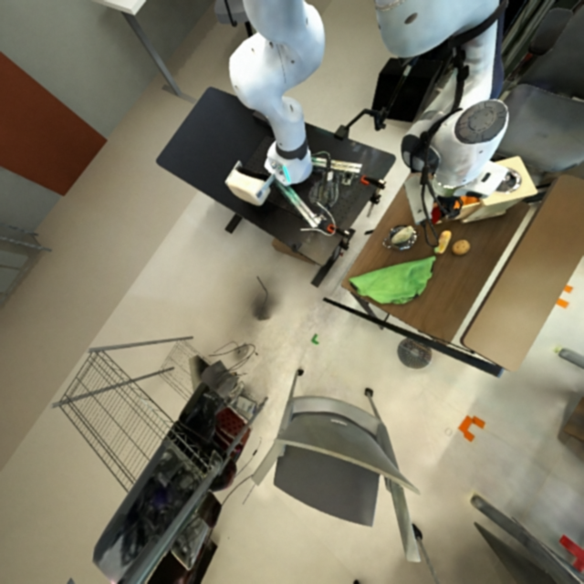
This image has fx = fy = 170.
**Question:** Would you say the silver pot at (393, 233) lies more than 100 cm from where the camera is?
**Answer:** No

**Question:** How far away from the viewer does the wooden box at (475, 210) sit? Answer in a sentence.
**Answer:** In camera coordinates, the wooden box at (475, 210) has a depth of 62.3 cm.

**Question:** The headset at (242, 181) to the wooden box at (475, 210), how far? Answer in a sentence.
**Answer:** In the real scene, the headset at (242, 181) and the wooden box at (475, 210) are separated by 88.4 cm, point to point.

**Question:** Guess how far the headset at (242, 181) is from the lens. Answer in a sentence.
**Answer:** The headset at (242, 181) lies at roughly 70.0 cm from the camera.

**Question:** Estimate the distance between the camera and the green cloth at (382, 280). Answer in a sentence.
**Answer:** The distance between the lens and the green cloth at (382, 280) is 70.6 cm.

